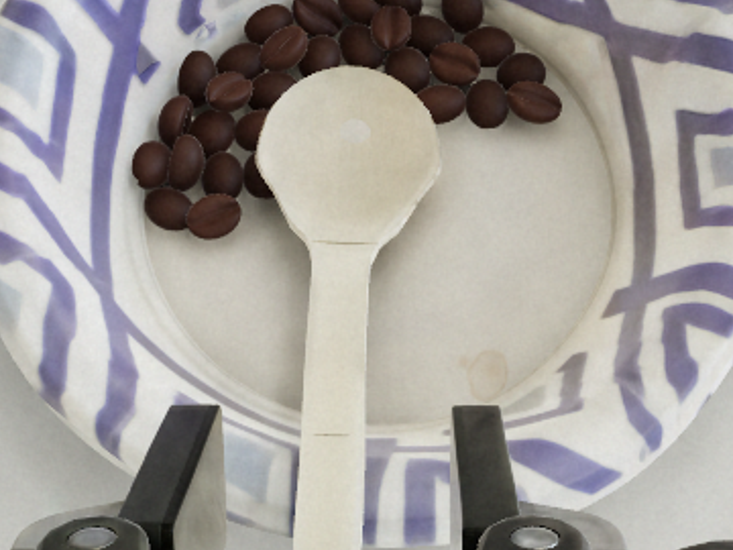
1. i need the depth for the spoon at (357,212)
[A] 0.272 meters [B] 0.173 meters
[A] 0.272 meters
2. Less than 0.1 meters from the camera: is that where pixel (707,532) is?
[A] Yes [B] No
[B] No
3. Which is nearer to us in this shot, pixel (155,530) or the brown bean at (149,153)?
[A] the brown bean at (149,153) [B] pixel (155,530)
[B] pixel (155,530)
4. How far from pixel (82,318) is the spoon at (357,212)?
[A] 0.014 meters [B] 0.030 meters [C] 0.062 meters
[C] 0.062 meters
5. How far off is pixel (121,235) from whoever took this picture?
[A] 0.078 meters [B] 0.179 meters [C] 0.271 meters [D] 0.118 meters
[C] 0.271 meters
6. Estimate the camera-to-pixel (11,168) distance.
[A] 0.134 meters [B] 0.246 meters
[B] 0.246 meters
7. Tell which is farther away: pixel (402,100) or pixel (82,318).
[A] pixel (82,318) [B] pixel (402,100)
[B] pixel (402,100)
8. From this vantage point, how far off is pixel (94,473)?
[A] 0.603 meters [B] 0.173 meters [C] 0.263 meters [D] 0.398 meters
[C] 0.263 meters
